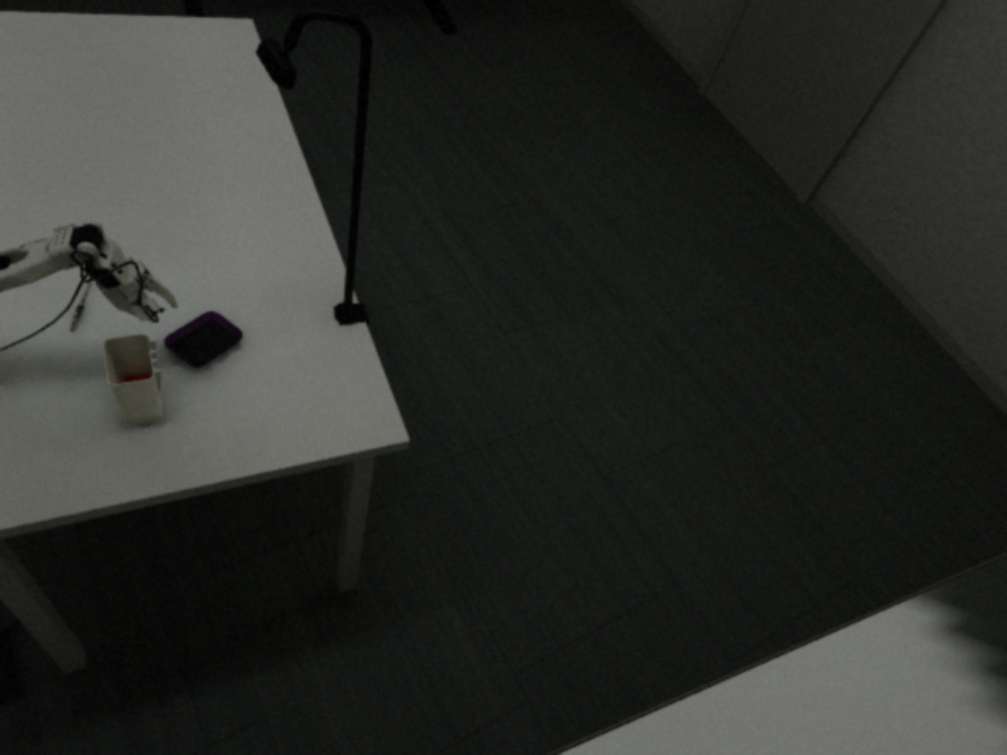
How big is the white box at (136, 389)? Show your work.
Actual size ≈ 13.3 cm
Edges: (128, 336), (141, 422)
Apparent size = sqrt((141 - 128)^2 + (422 - 336)^2) = 87 px
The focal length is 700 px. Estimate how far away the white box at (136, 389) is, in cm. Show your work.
Depth = focal length * actual size / apparent size = 700 * 13.3 / 87 = 107.0 cm
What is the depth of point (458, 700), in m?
1.626
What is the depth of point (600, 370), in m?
2.374
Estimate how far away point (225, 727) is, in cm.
149.1
